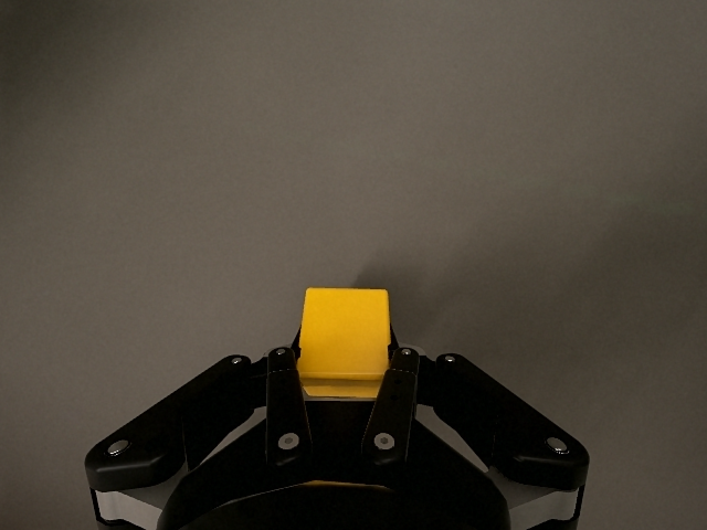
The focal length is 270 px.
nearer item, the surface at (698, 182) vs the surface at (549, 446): The surface at (549, 446)
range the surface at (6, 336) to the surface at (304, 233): 26.1 centimeters
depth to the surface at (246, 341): 22.5 centimeters
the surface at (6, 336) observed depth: 22.7 centimeters
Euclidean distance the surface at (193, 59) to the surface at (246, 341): 23.6 centimeters
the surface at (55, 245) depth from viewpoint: 22.6 centimeters
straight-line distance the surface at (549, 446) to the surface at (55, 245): 34.2 centimeters
